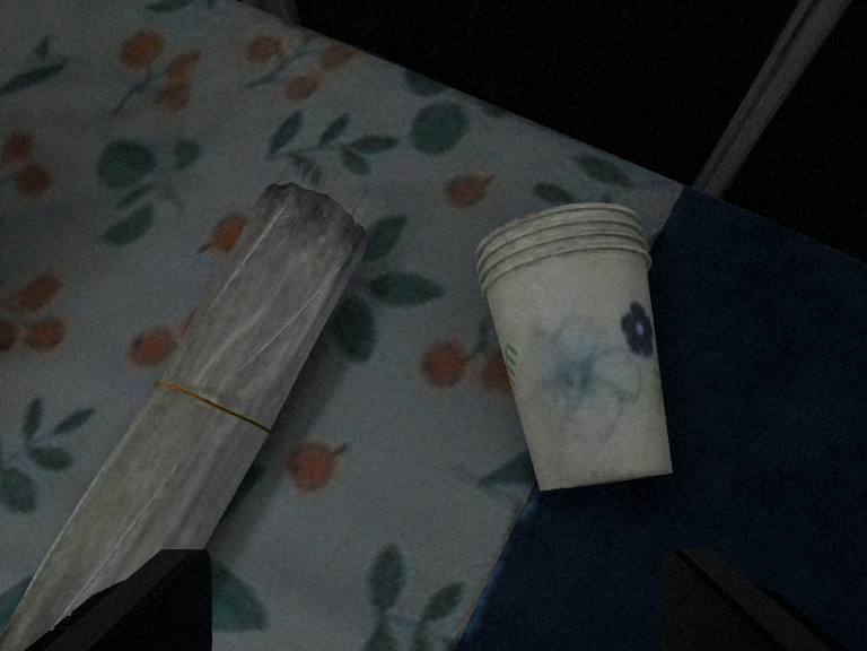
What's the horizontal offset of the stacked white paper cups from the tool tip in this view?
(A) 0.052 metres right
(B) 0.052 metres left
(A)
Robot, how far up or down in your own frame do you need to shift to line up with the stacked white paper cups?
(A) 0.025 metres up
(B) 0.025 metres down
(A)
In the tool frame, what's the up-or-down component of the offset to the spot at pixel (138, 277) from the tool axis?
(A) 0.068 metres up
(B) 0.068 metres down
(A)
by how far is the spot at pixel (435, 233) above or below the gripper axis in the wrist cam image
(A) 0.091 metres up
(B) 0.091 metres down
(A)
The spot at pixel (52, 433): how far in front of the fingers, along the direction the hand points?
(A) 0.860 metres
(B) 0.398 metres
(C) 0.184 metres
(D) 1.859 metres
(C)
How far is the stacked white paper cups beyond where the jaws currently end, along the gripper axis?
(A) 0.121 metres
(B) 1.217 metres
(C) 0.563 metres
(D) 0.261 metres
(A)
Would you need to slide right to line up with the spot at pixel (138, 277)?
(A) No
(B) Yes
(A)
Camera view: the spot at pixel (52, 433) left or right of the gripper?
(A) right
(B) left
(B)
